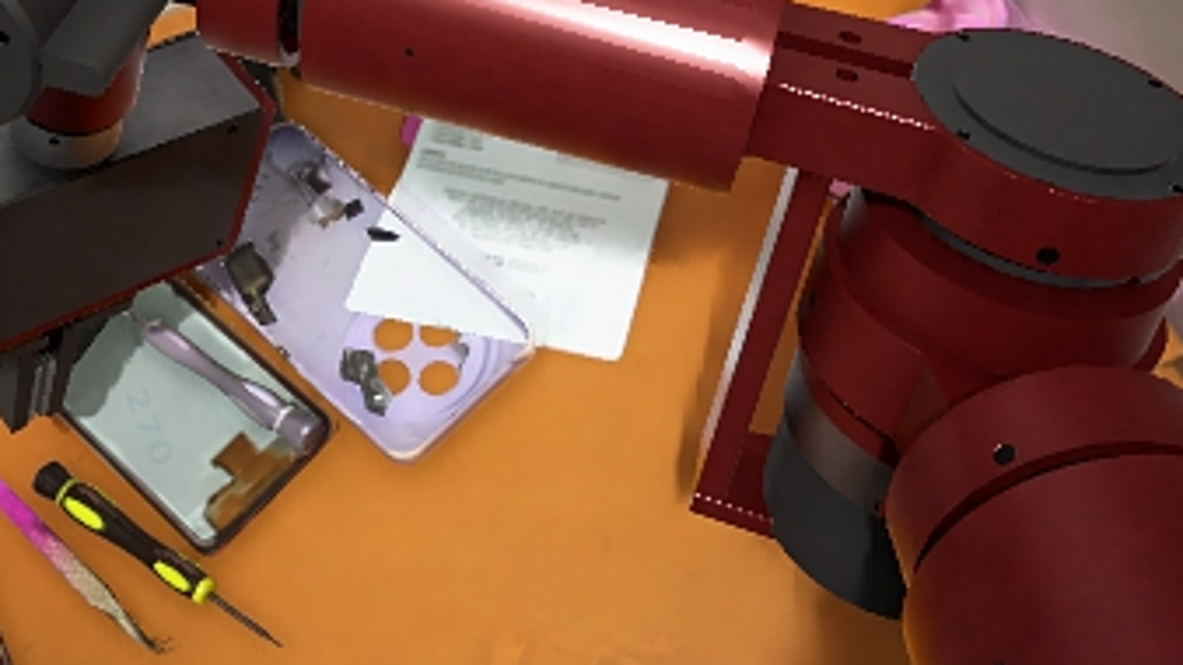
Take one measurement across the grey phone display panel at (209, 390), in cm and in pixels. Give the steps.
Physical size ≈ 8.2 cm
Opposite edges: (124, 479), (255, 343)
Apparent size = sqrt((255 - 124)^2 + (479 - 343)^2) = 189 px
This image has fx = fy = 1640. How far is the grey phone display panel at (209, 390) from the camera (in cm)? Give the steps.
Distance = focal length * physical size / apparent size = 1640 * 8.2 / 189 = 71.2 cm
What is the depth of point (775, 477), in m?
0.46
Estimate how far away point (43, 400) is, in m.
0.65
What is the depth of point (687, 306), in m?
0.73
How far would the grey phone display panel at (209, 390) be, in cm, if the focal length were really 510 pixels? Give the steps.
Distance = focal length * physical size / apparent size = 510 * 8.2 / 189 = 22.1 cm
